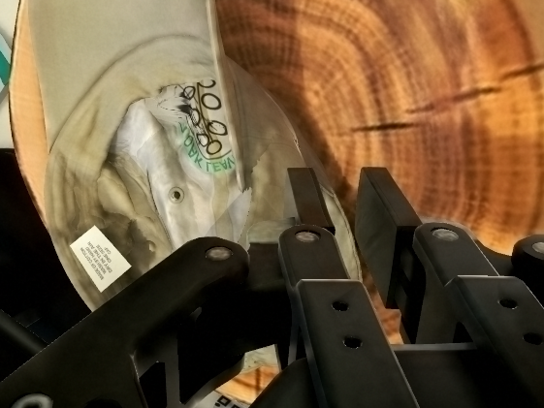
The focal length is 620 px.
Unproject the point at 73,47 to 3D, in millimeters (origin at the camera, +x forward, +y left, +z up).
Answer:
(319, 105, 83)

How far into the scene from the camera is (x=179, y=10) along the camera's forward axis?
0.935ft

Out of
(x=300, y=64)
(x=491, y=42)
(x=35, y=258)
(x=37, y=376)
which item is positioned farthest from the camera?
(x=35, y=258)

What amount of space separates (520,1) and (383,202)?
0.492 ft

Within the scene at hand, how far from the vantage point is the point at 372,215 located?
0.508 ft

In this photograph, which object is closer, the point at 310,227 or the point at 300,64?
the point at 310,227

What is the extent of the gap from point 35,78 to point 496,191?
10.63 inches

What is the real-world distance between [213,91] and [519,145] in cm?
14.3

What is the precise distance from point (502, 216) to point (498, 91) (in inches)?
2.20

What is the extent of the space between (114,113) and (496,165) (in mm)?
198

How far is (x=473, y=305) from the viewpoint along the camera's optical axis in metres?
0.099

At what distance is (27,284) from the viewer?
0.525 metres

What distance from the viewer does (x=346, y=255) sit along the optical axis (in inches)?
11.27

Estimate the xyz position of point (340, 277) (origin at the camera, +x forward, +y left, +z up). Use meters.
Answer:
(0.112, -0.012, -0.013)

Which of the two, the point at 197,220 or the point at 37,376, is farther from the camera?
the point at 197,220

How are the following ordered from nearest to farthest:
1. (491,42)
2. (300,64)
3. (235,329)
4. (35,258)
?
(235,329), (491,42), (300,64), (35,258)

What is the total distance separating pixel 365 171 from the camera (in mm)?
164

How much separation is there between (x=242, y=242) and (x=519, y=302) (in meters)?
0.154

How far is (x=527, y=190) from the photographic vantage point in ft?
0.896

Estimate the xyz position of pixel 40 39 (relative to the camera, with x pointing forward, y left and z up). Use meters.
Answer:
(0.317, 0.121, 0.086)

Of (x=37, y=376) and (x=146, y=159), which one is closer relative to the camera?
(x=37, y=376)

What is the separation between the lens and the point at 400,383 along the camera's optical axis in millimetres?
81

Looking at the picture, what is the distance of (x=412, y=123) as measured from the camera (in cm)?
28.1
